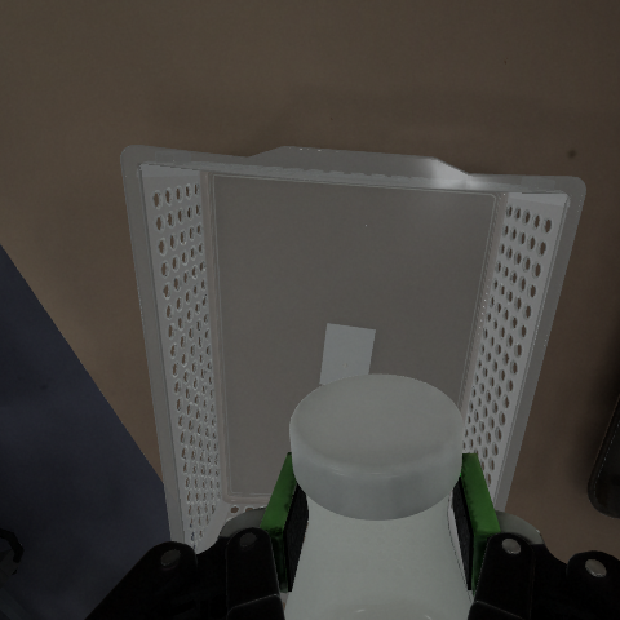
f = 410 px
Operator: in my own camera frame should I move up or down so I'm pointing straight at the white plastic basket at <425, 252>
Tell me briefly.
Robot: Go up.
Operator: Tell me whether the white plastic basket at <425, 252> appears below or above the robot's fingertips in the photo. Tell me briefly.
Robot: In the photo, the white plastic basket at <425, 252> is above the robot's fingertips.
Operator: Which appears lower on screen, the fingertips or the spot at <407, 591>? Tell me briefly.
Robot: In the frame, the spot at <407, 591> appears lower than the fingertips.
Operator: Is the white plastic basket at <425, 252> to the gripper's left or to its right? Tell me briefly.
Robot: Right.
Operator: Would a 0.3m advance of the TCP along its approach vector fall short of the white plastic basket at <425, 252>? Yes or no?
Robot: No.
